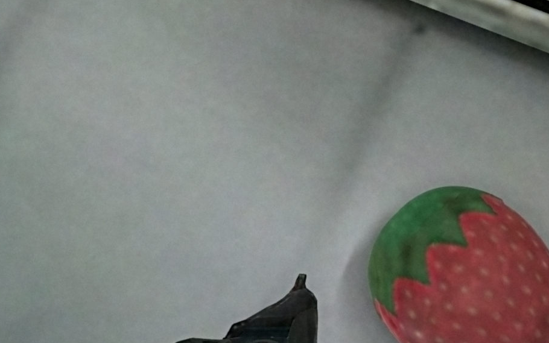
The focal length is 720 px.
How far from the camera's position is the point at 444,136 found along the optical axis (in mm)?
235

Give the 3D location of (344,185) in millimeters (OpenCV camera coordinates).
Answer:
(23, 5, 234)

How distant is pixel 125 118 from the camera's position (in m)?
0.25

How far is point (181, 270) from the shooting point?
0.760 feet

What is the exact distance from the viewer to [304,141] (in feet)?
0.79

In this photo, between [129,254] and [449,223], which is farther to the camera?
[129,254]

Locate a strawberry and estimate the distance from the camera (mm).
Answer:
(467, 270), 179 mm

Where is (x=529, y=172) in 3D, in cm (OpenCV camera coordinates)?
(8.2, 0.0, 22.9)

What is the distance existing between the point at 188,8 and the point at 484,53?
106mm

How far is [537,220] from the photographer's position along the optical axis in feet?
0.73

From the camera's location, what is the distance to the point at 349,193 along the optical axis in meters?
0.23

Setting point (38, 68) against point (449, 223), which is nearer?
point (449, 223)

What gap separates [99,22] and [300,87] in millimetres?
78

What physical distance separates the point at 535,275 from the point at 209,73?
0.422 feet

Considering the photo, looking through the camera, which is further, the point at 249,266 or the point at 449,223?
the point at 249,266

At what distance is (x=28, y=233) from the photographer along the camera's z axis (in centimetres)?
24.1

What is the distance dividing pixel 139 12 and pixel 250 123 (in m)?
0.06

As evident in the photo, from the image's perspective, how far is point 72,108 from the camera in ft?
0.83
